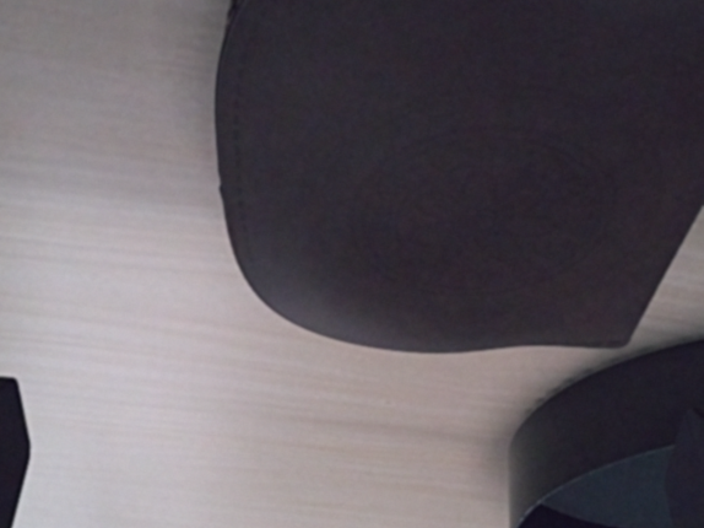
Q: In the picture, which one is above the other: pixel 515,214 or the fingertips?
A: pixel 515,214
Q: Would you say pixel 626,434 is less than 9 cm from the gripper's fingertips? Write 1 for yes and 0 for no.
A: 0
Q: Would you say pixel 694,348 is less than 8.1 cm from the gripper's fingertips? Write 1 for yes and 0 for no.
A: 0
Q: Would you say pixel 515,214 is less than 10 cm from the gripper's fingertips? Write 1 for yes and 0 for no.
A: 1
